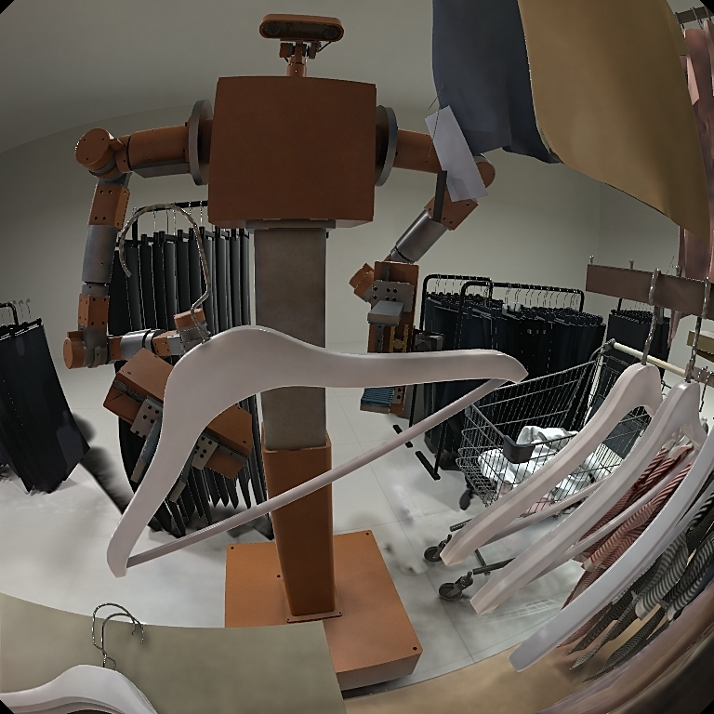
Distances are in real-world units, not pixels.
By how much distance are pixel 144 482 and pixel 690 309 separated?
0.475 meters

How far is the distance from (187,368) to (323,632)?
0.344 m

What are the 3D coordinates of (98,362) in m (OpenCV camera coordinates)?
(-0.522, 0.010, 0.550)

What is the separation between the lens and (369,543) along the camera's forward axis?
1146 mm

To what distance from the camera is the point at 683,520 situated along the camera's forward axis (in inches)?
8.03

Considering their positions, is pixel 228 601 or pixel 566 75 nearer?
pixel 566 75

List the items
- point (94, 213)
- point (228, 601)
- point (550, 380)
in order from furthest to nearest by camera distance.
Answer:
point (550, 380) → point (228, 601) → point (94, 213)

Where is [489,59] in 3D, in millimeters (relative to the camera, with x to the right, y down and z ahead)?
(141, -317, 245)

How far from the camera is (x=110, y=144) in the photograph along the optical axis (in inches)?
15.39

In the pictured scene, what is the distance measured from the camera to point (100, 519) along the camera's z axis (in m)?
1.326

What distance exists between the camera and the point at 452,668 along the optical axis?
796 millimetres

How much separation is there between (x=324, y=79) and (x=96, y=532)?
6.700 feet

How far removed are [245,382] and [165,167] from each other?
0.503m

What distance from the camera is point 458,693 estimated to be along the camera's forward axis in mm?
638

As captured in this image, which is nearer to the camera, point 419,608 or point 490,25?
point 490,25

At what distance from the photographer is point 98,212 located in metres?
0.489

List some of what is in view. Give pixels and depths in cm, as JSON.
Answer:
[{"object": "white hanger", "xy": [586, 608], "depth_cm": 13.7}, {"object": "hanging tan shirt", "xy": [584, 120], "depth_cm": 22.2}, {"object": "metal shopping cart", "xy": [512, 456], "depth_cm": 83.1}]

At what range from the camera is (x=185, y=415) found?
0.210m
